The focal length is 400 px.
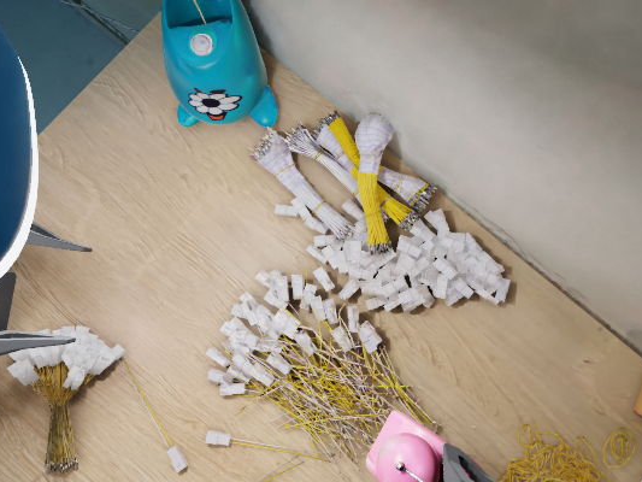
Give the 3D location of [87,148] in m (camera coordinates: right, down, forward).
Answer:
(-0.295, -0.117, 0.527)

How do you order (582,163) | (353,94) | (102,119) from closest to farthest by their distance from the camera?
(582,163), (353,94), (102,119)

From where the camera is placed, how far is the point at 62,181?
0.524 meters

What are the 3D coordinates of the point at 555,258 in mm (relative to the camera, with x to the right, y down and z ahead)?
(262, 19, 439)

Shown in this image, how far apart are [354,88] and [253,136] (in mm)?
151

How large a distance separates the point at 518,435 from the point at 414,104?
396 mm

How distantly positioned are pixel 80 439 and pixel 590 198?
588 mm

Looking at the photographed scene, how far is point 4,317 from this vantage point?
372 millimetres

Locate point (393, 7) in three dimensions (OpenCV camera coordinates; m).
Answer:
(0.052, -0.166, 0.286)

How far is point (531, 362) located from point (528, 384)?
0.027 metres

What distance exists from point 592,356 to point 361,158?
1.202ft

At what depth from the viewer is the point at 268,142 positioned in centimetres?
48.4

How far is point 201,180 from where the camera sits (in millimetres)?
517

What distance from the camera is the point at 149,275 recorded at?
506 millimetres

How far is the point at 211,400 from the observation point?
487 millimetres

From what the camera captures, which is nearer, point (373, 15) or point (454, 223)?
point (373, 15)

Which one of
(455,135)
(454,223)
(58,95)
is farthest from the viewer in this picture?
(58,95)

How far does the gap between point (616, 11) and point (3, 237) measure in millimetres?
264

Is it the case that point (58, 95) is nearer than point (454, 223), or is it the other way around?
point (454, 223)

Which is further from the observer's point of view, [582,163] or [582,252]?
[582,252]

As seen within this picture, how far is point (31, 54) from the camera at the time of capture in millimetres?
1394

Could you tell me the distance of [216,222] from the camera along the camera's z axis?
51.1cm

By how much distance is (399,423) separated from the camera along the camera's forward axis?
33.9 cm
